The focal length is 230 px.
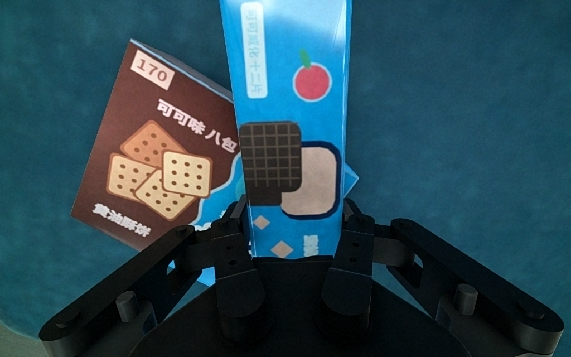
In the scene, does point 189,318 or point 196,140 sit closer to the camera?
point 189,318

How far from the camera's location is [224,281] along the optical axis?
0.065 m

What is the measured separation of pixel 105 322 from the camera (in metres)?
0.067

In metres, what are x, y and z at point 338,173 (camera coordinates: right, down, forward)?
(0.025, -0.002, 0.110)

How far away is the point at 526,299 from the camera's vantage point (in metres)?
0.062

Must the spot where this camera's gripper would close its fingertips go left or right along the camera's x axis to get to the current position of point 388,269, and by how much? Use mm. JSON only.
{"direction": "right", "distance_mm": 46}

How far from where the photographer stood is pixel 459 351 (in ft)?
0.173

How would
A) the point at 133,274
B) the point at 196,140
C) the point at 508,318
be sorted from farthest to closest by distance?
the point at 196,140 > the point at 133,274 > the point at 508,318

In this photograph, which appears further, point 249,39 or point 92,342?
point 249,39

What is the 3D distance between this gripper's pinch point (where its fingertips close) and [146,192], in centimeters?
10.2

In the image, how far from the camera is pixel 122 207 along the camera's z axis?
0.543 ft

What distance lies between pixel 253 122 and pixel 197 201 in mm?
87

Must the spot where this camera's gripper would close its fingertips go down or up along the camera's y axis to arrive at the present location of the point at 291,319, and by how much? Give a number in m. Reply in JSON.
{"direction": "down", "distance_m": 0.018}

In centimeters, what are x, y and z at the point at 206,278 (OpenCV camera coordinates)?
(-6.3, 7.9, 18.3)

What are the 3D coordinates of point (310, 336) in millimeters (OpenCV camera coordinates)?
(6, 39, 57)

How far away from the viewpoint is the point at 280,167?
0.109 metres

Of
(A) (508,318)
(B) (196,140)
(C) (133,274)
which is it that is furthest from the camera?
(B) (196,140)

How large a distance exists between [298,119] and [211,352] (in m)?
0.086

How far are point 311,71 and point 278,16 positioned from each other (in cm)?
2.4

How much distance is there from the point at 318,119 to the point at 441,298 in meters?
0.079

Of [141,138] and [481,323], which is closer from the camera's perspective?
[481,323]

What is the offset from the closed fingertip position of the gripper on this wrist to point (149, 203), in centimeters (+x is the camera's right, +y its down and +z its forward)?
(-10.1, -0.2, 1.0)

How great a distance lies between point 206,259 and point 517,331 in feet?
0.356

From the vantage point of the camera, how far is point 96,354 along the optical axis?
6.2 cm

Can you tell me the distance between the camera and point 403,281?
0.101m

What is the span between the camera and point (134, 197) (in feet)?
0.535

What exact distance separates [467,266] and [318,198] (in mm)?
61
